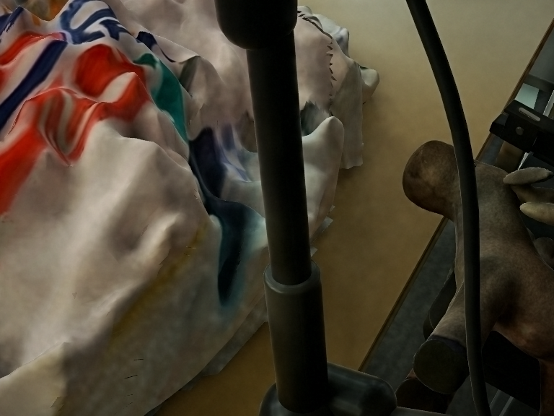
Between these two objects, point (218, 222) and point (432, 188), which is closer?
point (218, 222)

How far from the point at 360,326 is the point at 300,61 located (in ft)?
0.61

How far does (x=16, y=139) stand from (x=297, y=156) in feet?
0.77

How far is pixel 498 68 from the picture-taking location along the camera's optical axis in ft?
2.51

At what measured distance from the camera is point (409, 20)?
80.3 centimetres

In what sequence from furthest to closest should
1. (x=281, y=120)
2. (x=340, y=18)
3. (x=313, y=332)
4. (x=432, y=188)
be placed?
1. (x=340, y=18)
2. (x=432, y=188)
3. (x=313, y=332)
4. (x=281, y=120)

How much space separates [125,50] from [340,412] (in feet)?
0.86

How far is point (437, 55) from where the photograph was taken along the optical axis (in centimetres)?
18.3

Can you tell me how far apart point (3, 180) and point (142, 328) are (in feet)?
0.34

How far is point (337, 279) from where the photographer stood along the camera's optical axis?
581 millimetres

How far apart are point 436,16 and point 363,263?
316 mm

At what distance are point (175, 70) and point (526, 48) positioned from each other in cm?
38.8

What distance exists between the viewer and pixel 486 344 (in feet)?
1.78

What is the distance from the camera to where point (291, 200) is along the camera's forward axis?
0.913 feet

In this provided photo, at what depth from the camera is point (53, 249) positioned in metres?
0.45

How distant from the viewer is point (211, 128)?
1.725 ft

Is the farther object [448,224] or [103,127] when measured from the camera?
[448,224]

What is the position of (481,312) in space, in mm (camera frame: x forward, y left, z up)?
(476, -109, -56)

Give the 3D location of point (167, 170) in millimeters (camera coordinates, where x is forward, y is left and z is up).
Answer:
(441, 54, 18)

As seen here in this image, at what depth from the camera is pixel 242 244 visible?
1.620 feet

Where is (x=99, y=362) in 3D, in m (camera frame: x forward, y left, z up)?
(0.438, 0.087, -0.076)

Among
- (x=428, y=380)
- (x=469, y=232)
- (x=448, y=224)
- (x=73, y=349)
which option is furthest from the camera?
(x=448, y=224)
